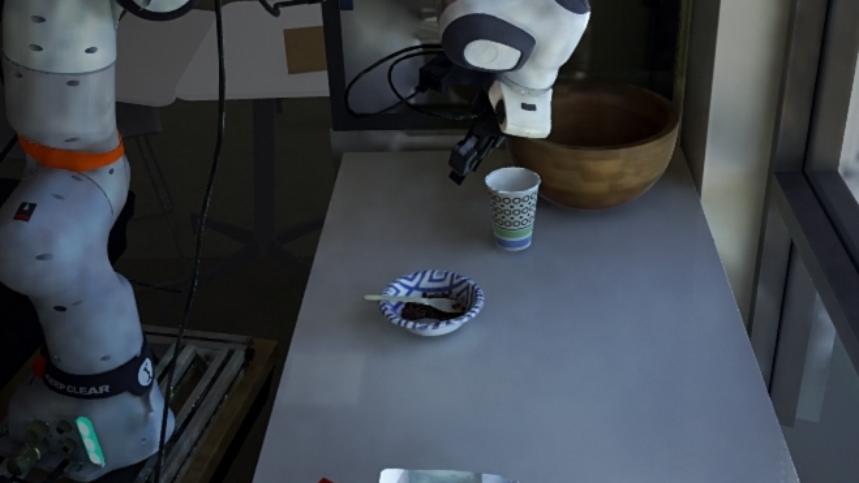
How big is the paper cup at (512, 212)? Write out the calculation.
Real span ≈ 13.5 cm
Edges: (512, 167), (512, 250)
Span in the image = 250 − 167 = 83 px
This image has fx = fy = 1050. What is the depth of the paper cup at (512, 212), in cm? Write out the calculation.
Depth = focal length × real span ÷ span in the image = 1050 × 13.5 ÷ 83 = 170.8 cm
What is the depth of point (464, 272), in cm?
165.4
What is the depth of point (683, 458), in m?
1.282
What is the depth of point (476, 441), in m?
1.313
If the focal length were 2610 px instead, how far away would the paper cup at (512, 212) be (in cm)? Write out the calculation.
Depth = focal length × real span ÷ span in the image = 2610 × 13.5 ÷ 83 = 424.5 cm
